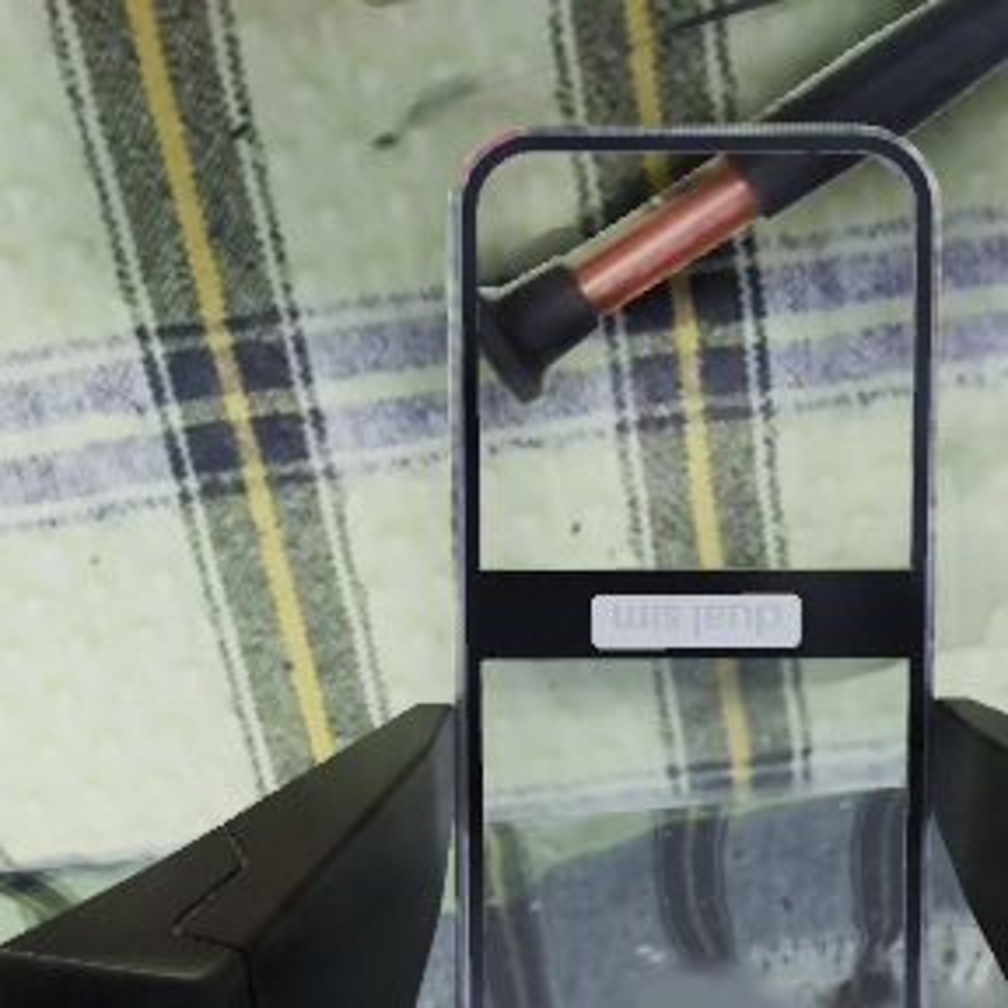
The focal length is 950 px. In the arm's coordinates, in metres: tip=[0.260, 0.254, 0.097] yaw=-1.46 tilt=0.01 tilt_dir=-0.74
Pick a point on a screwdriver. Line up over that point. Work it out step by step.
Screwdriver: at (652, 232)
Going straight down, the gripper lands at: (642, 590)
Error right in the picture ≈ 0.000 m
Error up in the picture ≈ 0.057 m
Picture right, in the arm's axes = (cos(yaw), sin(yaw)) = (cos(-1.46), sin(-1.46)) = (0.111, -0.994)
Picture up, in the arm's axes = (-sin(yaw), cos(yaw)) = (0.994, 0.111)
Move = error right × picture right + error up × picture up = 0.000 × (0.111, -0.994) + 0.057 × (0.994, 0.111) = (0.057, 0.006) m
Target = tip + move = (0.260, 0.254) + (0.057, 0.006) = (0.317, 0.260) m
Length of the move = √(0.057² + 0.006²) = 0.057 m
Lined up to begin with (within 0.02 m)? 0.057 ≥ 0.02, so no
